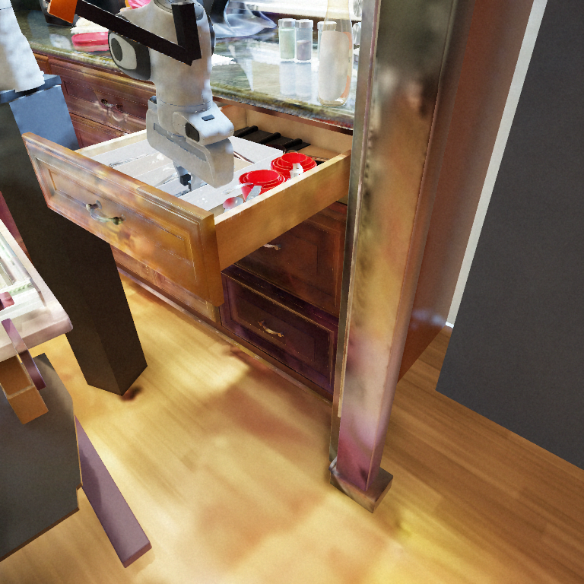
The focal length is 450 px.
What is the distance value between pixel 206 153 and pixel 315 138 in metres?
0.46

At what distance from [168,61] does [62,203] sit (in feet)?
1.29

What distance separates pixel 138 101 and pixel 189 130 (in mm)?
660

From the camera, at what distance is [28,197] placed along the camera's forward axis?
1041 millimetres

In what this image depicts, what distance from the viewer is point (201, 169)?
0.75 metres

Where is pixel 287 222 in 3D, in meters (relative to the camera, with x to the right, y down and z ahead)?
(-0.008, -0.125, 0.808)

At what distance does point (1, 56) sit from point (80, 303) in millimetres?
604

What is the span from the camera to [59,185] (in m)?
0.86

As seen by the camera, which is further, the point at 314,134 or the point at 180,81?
the point at 314,134

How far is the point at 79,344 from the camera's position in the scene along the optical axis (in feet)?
4.46

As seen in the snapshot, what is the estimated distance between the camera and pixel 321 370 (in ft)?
4.25

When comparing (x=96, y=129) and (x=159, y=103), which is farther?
(x=96, y=129)

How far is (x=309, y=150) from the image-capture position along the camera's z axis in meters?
1.08

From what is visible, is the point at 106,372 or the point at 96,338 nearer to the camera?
the point at 96,338

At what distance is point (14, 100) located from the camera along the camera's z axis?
2.963 feet

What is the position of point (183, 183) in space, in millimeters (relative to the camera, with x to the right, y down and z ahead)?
(-200, -200, 827)

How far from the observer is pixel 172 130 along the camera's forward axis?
715mm
